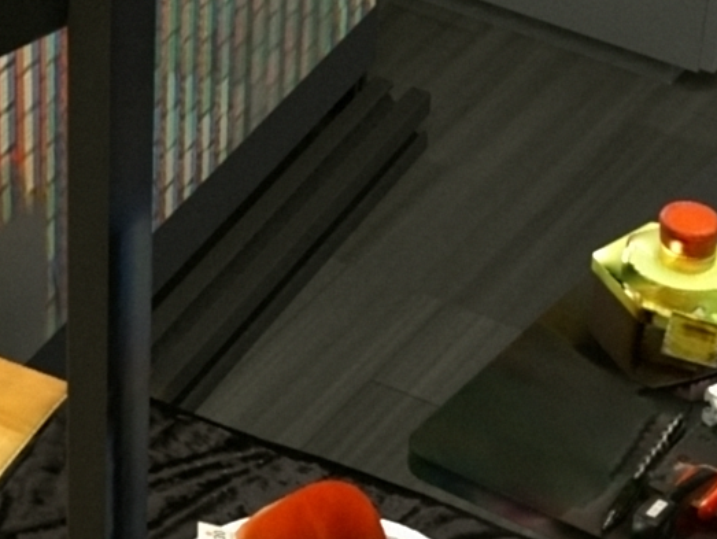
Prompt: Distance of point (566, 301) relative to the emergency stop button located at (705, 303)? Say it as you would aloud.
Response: Fourteen centimetres.

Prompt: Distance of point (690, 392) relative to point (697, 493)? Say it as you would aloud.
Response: Fourteen centimetres.

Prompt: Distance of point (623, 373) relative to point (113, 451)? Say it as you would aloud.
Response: Ninety-seven centimetres.

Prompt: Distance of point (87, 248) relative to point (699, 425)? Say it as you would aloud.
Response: Ninety-seven centimetres.

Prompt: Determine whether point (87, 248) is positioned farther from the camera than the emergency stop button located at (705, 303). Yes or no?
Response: No.

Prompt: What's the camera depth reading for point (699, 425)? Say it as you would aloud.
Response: Two hundred eight centimetres.

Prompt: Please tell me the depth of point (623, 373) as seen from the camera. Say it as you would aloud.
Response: Two hundred fourteen centimetres.

